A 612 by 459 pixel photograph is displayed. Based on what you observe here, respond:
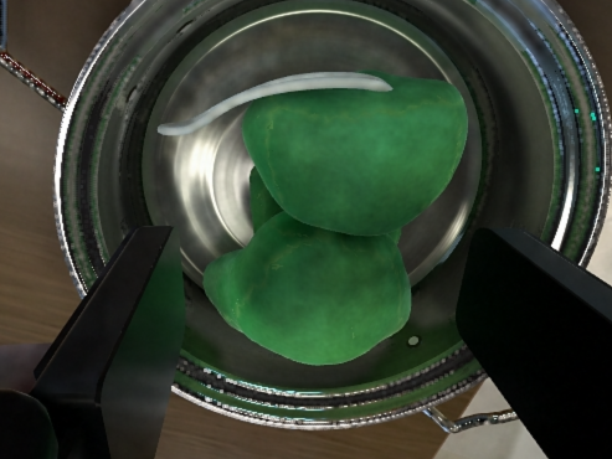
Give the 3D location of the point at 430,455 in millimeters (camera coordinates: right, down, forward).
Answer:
(41, 77, 150)

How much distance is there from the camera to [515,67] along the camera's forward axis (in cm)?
7.7

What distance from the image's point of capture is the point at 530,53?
7.1cm

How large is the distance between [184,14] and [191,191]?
46 millimetres

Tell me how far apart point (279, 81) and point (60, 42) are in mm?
57

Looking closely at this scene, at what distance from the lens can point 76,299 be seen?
0.365 ft

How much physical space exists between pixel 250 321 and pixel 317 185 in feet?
0.113

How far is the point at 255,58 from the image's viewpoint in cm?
8.8

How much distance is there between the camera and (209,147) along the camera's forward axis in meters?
0.096

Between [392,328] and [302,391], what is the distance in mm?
29

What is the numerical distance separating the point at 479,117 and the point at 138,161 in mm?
82

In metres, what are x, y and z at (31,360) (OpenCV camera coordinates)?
(-0.028, 0.013, 0.039)

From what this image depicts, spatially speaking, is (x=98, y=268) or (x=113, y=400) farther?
(x=98, y=268)

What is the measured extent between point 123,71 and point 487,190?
0.087m

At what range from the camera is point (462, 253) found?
0.365ft

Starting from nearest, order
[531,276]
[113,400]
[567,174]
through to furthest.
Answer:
1. [113,400]
2. [531,276]
3. [567,174]

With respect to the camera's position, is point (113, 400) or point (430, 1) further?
point (430, 1)

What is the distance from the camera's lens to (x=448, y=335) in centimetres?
10.1

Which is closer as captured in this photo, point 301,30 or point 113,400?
point 113,400

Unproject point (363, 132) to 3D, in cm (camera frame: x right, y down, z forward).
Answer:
(0.9, -1.6, 6.5)

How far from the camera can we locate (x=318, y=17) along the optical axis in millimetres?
86

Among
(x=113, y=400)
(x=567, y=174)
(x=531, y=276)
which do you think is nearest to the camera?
(x=113, y=400)

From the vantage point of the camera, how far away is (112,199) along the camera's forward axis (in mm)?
83
